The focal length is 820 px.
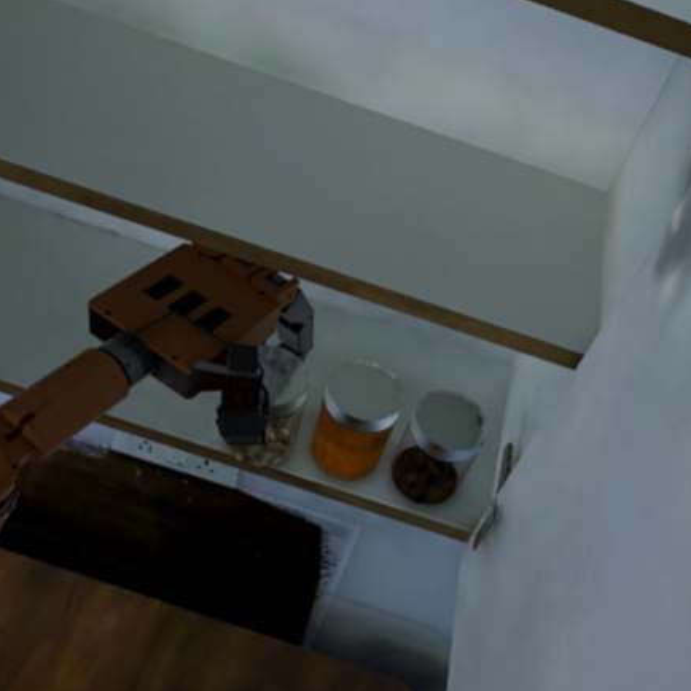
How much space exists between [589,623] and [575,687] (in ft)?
0.131

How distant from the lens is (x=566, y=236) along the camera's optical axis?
805mm

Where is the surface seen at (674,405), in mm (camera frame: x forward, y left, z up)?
(471, -195, -35)

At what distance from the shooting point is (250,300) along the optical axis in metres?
0.751

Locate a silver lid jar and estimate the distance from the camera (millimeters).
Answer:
[440, 481], 863 millimeters

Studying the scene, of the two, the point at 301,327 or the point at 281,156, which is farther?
the point at 301,327

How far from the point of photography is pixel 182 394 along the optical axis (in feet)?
2.294

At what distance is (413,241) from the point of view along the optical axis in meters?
0.749

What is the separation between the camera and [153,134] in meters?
0.776

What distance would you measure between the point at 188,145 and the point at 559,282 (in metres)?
0.367

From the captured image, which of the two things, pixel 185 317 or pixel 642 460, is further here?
pixel 185 317

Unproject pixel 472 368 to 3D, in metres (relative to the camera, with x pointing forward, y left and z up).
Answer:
(1.070, -0.168, -0.031)

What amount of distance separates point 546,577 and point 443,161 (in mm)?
443

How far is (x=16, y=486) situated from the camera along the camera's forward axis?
635 millimetres

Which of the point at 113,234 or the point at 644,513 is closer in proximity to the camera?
the point at 644,513

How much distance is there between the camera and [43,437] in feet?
2.010

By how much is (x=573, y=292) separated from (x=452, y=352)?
347mm

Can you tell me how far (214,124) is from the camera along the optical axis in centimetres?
80.6
